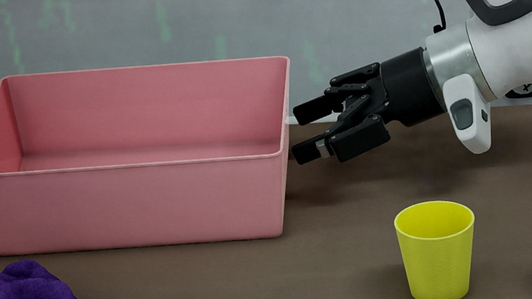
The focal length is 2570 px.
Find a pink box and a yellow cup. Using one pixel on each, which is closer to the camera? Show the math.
Pink box: at (172, 119), depth ≈ 283.3 cm
Yellow cup: at (449, 243), depth ≈ 245.9 cm
Depths: 245.9 < 283.3
Closer to the camera: yellow cup
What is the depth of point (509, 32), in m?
2.628
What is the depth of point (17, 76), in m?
2.820
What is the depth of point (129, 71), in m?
2.813
